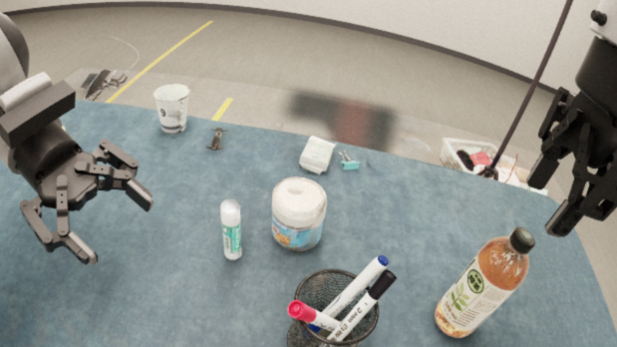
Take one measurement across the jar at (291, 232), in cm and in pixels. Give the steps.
Actual size ≈ 7.0 cm
Endpoints: (272, 230), (319, 237)
Size in the image = √((319 - 272)² + (237 - 230)²) = 48 px
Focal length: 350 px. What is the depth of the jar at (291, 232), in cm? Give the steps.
Depth = focal length × actual size / size in the image = 350 × 7.0 / 48 = 51.0 cm
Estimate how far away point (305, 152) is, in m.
0.648
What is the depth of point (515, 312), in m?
0.488
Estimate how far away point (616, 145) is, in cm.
19.5
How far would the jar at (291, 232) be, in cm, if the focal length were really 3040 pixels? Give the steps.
Depth = focal length × actual size / size in the image = 3040 × 7.0 / 48 = 443.3 cm
